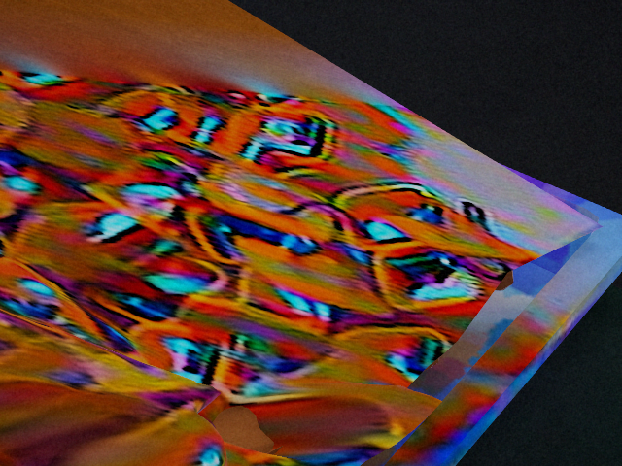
* **distance to the point at (7, 33) minus distance to the point at (275, 183):** 3.4 inches
* **distance to the point at (248, 51) minus distance to the point at (326, 357):** 5.5 inches
* **the point at (180, 87) to the point at (248, 51) dist:** 1.4 inches
* **the point at (67, 196) z-depth:** 22.2 inches
* **direct distance the point at (275, 183)–the point at (67, 196):** 2.8 inches
* **distance between the point at (364, 149) and the point at (326, 357):** 4.2 inches
* **the point at (180, 87) depth estimate:** 24.3 inches
* **the point at (364, 149) distance from lens:** 22.8 inches
